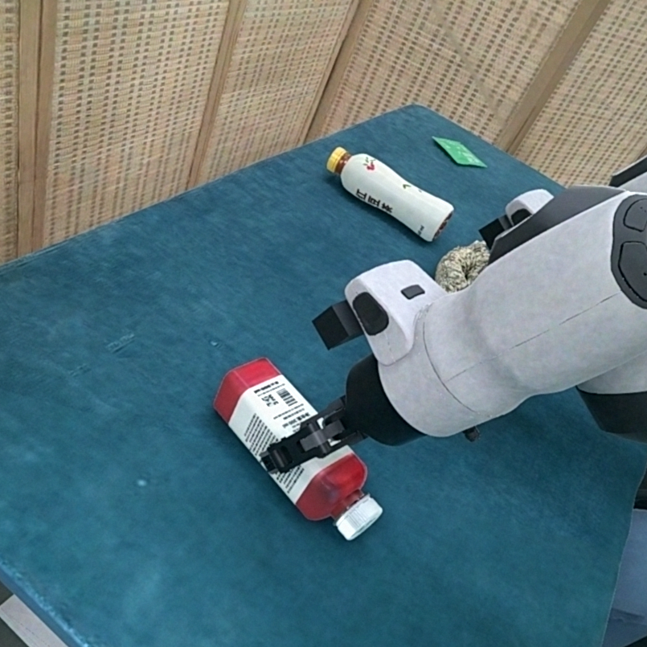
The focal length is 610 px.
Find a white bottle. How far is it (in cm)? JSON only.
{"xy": [423, 214], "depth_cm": 95.6}
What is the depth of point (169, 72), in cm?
111.1
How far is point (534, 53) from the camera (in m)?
1.402
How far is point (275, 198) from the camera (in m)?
0.942
